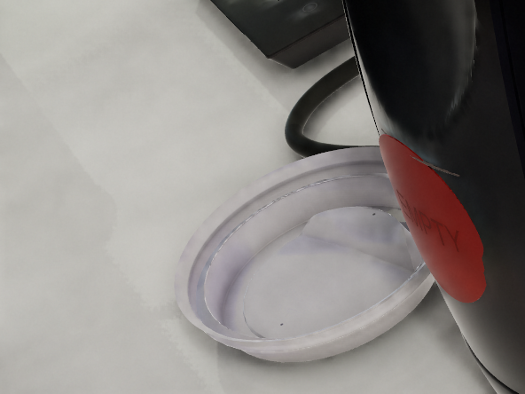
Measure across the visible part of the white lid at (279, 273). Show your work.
Physical size ~ 7.6 cm
Edges: (183, 314), (402, 221)
Size in the image = sqrt((402 - 183)**2 + (314 - 221)**2) = 238 px
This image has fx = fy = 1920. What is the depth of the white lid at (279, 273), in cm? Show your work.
Distance = focal length * physical size / size in the image = 1920 * 7.6 / 238 = 61.3 cm
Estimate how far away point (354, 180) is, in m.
0.640
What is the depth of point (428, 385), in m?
0.561
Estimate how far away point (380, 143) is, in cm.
50.7
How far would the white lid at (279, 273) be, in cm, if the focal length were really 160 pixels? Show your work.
Distance = focal length * physical size / size in the image = 160 * 7.6 / 238 = 5.1 cm
